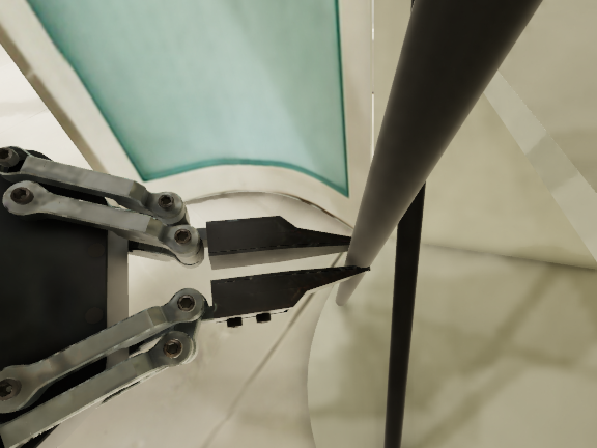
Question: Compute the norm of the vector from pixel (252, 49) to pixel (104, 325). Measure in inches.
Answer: 12 inches.

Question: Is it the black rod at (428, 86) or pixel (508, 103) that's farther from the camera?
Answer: Pixel (508, 103).

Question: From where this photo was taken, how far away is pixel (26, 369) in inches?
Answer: 4 inches.

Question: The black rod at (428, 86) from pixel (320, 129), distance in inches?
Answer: 13 inches.

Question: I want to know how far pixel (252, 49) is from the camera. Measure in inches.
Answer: 13 inches.

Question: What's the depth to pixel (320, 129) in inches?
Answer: 14 inches.

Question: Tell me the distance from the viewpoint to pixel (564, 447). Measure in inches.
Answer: 9 inches.

